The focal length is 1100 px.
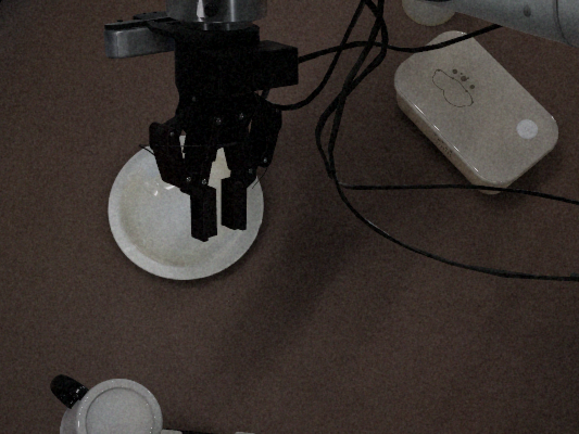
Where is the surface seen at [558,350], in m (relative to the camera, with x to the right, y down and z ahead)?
(0.313, 0.156, 1.278)

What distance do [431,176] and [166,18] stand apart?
47.1 centimetres

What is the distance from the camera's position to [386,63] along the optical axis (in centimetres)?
141.1

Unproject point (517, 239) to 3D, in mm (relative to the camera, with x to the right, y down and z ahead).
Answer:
(275, 27, 1327)

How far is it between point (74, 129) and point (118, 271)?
197 millimetres

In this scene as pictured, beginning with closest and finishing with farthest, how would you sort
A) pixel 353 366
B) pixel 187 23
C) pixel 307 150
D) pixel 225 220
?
pixel 187 23 < pixel 225 220 < pixel 353 366 < pixel 307 150

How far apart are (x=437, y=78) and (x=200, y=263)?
0.361 m

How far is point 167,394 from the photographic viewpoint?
1257mm

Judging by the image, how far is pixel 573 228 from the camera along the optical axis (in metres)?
1.332

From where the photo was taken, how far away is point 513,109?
4.319 feet

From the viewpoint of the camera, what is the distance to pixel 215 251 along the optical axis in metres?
1.310

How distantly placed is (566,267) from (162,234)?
0.485 metres

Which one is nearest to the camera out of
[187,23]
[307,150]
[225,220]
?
[187,23]

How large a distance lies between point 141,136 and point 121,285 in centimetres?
19.5

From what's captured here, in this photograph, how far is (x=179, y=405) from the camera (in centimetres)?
125.3

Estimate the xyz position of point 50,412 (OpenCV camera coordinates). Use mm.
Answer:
(-270, 222, 1249)

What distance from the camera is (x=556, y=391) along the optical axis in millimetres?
1261

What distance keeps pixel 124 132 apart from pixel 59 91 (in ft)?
0.336

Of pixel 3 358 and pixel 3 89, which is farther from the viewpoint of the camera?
pixel 3 89

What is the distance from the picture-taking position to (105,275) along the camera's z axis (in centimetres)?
130.8

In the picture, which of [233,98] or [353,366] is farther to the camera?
[353,366]

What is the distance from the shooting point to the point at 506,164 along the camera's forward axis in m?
1.290

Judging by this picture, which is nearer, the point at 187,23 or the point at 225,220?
the point at 187,23
